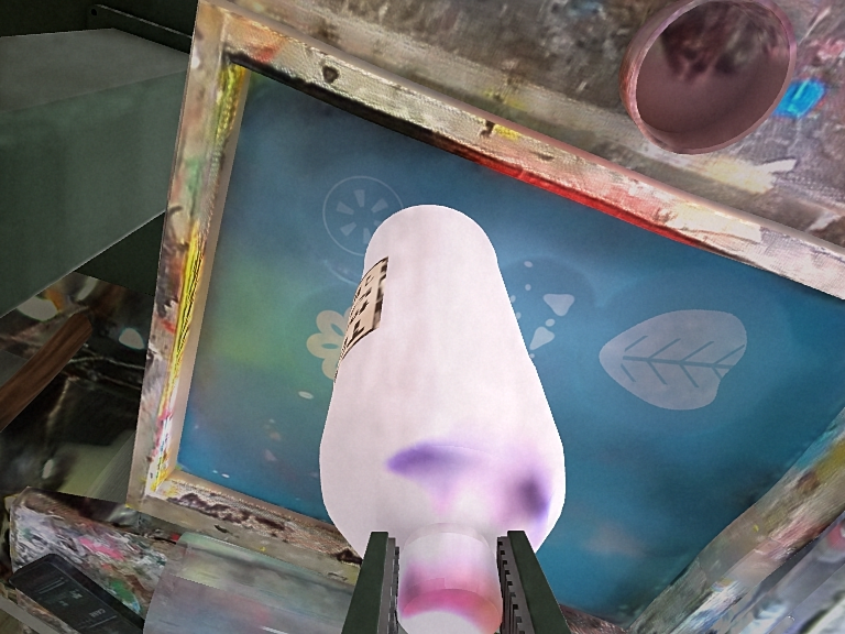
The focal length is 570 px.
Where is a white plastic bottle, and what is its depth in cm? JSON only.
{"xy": [476, 465], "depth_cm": 15.9}
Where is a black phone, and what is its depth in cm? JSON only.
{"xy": [70, 588], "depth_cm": 65.5}
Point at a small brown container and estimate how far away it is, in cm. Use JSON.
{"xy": [730, 70], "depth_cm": 32.9}
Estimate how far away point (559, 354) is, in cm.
44.4
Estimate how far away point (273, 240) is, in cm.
42.3
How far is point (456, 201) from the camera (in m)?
0.393
